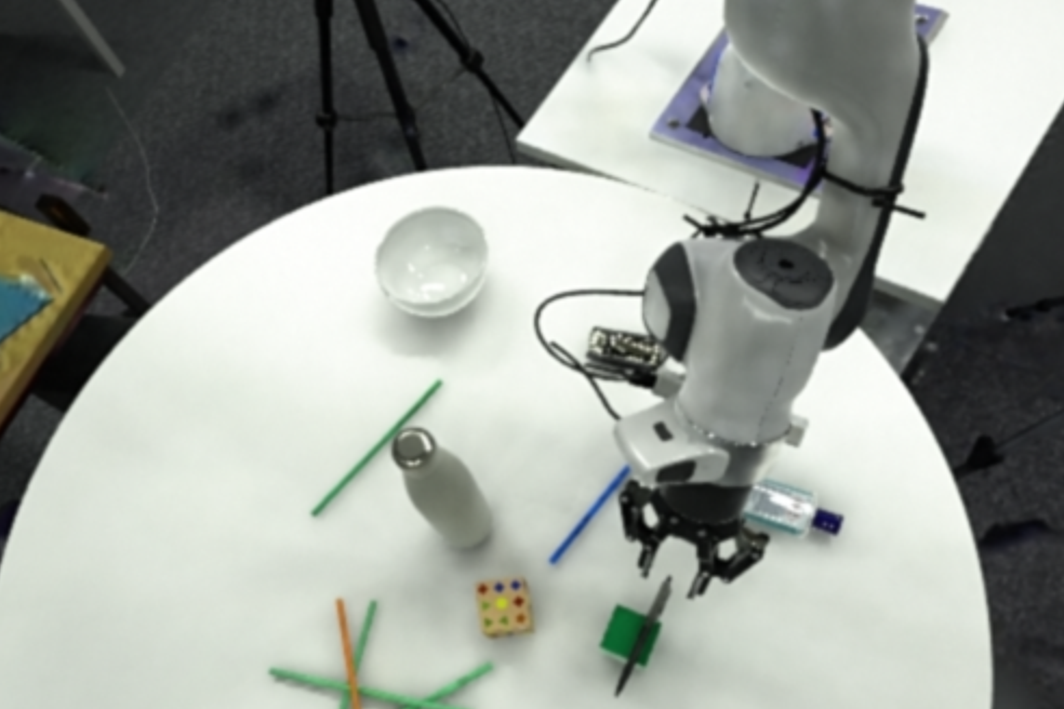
Which one is deeper in the image, the white bowl or the grey bottle at 446,513?

Probably the white bowl.

The colourful patterned cube at 494,608 — how wide is it in reality (centimeters)?

Around 5.8 cm across.

Judging by the image, how wide do you think the white bowl is (centimeters)?

About 15.5 cm, judging by the image.

Please give distance of the grey bottle at 446,513 from the white bowl at 429,271. I need it in centimeters.

approx 42.3 cm

